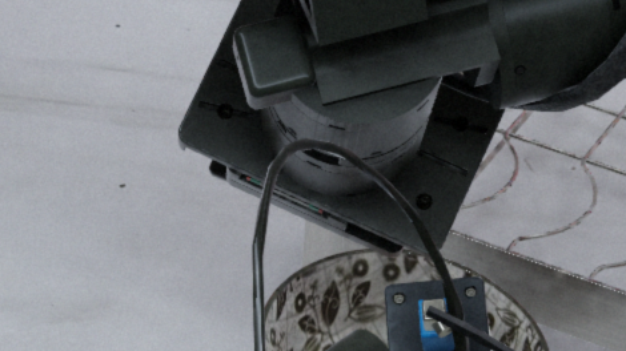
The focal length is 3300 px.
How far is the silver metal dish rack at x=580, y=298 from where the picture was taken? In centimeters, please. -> It's about 134cm away.
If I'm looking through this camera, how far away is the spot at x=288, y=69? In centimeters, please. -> Close to 104cm.
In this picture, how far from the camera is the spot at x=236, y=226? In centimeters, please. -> Around 147cm.
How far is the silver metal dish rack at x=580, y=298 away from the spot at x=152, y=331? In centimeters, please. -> Approximately 19cm.
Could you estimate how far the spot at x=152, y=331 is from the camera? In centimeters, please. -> The camera is 140cm from the spot at x=152, y=331.
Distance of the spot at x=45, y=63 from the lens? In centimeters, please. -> Approximately 156cm.
